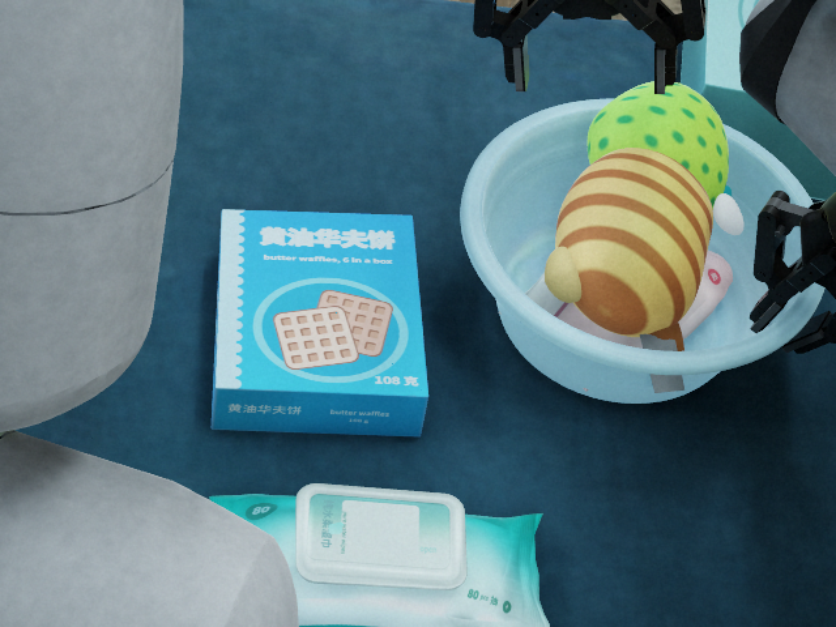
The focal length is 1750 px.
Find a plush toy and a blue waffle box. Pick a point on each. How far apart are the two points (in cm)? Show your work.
Plush toy: at (622, 230), depth ≈ 112.7 cm
Blue waffle box: at (314, 348), depth ≈ 115.4 cm
Gap in the image plane ≈ 21.4 cm
Depth gap = 115.4 - 112.7 = 2.7 cm
Distance = sqrt(gap in the image plane^2 + depth gap^2) = sqrt(21.4^2 + 2.7^2) = 21.6 cm
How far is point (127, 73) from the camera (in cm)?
52.1
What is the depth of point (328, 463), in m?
1.15
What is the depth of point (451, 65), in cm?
142.6
